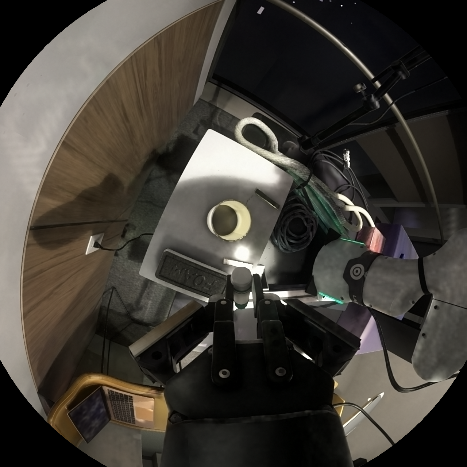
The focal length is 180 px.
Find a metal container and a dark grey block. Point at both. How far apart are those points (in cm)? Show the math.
Metal container: pixel (232, 228), depth ≈ 32.8 cm
Dark grey block: pixel (197, 271), depth ≈ 29.4 cm
Offset in the image plane ≈ 9.3 cm
Depth offset = 32.8 - 29.4 = 3.4 cm
Total distance = sqrt(offset in the image plane^2 + depth offset^2) = sqrt(9.3^2 + 3.4^2) = 9.9 cm
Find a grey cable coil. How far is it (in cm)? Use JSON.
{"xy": [303, 204], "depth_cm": 41.5}
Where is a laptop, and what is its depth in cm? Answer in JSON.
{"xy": [129, 402], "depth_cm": 41.1}
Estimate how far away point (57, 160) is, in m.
0.225
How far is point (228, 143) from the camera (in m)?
0.317
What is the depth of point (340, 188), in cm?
47.8
